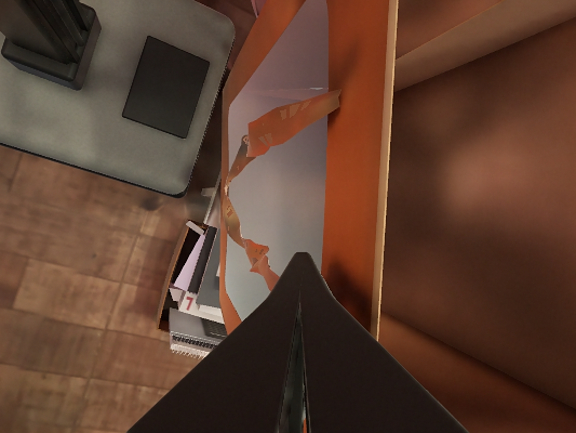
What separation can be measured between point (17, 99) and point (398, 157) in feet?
2.714

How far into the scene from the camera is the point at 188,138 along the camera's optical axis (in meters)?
0.897

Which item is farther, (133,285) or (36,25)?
(133,285)

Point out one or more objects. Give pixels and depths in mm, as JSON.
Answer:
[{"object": "white spiral notebook", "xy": [196, 350], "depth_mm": 857}]

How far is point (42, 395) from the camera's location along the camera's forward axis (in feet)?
3.312

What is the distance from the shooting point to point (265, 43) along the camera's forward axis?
201 mm

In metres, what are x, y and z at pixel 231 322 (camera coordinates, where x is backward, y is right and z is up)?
(-0.284, -0.043, -0.082)

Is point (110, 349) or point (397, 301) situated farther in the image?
point (110, 349)

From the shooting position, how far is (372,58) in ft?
0.307

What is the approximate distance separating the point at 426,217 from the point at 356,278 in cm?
24.2

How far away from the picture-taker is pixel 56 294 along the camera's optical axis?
3.293 feet

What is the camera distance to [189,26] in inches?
34.63

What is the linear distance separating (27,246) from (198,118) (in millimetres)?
572

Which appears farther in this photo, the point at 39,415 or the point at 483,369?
the point at 39,415

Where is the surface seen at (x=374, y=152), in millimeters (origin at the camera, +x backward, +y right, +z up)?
(-91, 22, 16)

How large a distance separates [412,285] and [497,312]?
0.286 ft

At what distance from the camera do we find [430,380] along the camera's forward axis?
216 millimetres

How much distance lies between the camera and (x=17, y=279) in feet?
3.192
